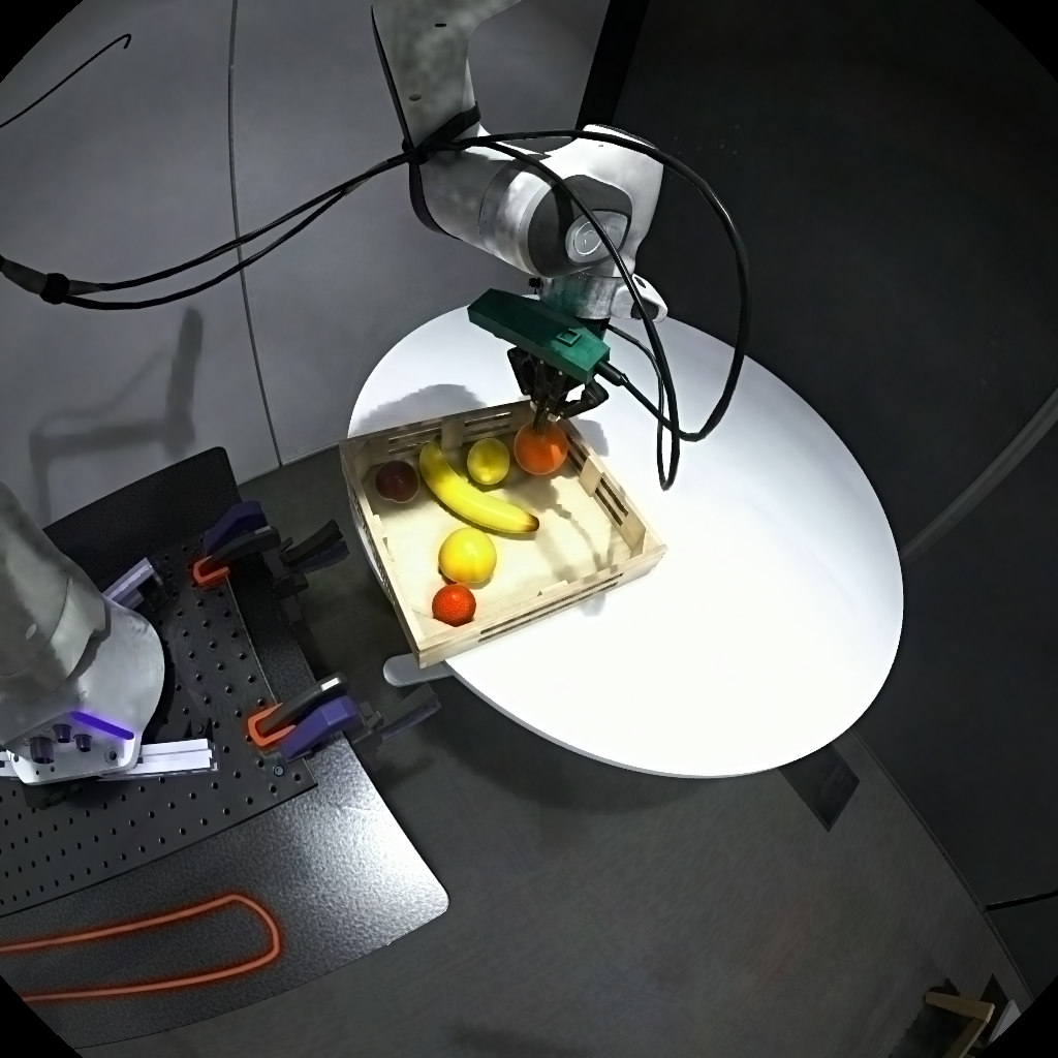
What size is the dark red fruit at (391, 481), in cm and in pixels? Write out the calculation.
Actual span ≈ 5.3 cm
Endpoints: (374, 481), (419, 481)
Span in the image = 419 - 374 = 45 px
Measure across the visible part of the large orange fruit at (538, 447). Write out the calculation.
Actual span ≈ 6.9 cm
Endpoints: (513, 446), (568, 449)
Span in the image = √((568 - 513)² + (449 - 446)²) = 55 px
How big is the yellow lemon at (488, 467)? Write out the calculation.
Actual span ≈ 5.8 cm
Endpoints: (488, 438), (488, 484)
Span in the image = 484 - 438 = 46 px
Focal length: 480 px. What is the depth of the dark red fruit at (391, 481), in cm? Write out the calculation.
Distance from the camera = focal length × actual span / span in the image = 480 × 5.3 / 45 = 56.5 cm
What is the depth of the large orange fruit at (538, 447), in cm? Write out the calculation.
Distance from the camera = focal length × actual span / span in the image = 480 × 6.9 / 55 = 60.2 cm
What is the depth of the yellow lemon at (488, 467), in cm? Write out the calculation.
Distance from the camera = focal length × actual span / span in the image = 480 × 5.8 / 46 = 60.5 cm
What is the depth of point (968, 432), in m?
0.736
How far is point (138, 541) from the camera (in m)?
0.433
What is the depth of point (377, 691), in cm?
112.0
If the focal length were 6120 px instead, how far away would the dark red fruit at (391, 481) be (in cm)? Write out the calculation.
Distance from the camera = focal length × actual span / span in the image = 6120 × 5.3 / 45 = 720.8 cm
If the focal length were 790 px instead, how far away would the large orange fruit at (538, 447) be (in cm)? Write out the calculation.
Distance from the camera = focal length × actual span / span in the image = 790 × 6.9 / 55 = 99.1 cm
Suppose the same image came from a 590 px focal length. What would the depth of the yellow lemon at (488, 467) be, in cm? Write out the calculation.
Distance from the camera = focal length × actual span / span in the image = 590 × 5.8 / 46 = 74.4 cm
